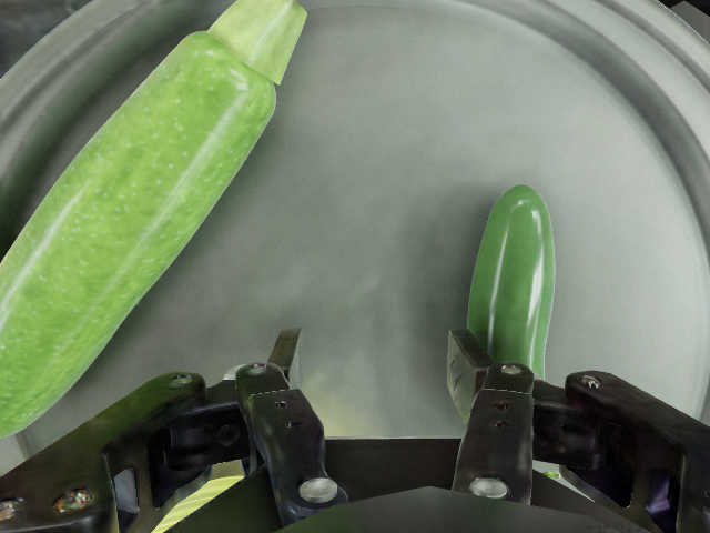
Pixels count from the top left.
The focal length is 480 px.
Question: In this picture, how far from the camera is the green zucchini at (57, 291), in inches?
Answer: It's about 6 inches away.

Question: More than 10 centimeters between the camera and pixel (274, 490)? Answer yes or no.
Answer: no

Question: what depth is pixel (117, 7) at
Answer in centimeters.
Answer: About 17 centimeters.

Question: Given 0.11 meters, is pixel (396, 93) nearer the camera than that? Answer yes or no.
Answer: no

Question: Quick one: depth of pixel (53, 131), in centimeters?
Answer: Roughly 18 centimeters from the viewpoint.

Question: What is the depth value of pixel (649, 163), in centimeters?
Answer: I'd say 19 centimeters.

